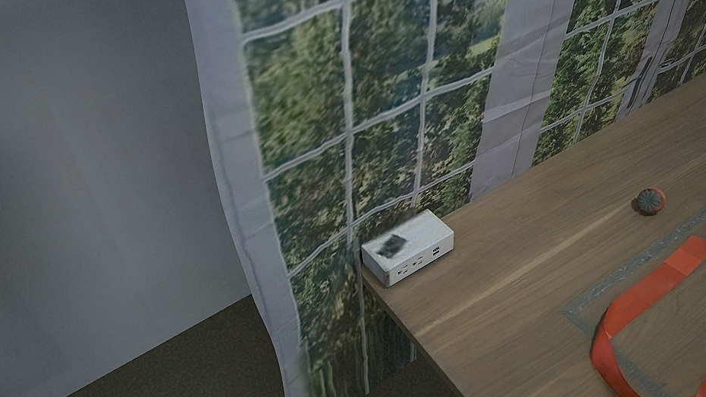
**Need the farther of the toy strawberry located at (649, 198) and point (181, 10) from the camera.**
Point (181, 10).

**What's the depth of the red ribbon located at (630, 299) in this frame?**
0.95 m.

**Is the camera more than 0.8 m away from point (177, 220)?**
Yes.

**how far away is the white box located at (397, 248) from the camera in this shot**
1.00 m.

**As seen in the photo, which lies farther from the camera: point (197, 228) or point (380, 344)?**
Point (197, 228).

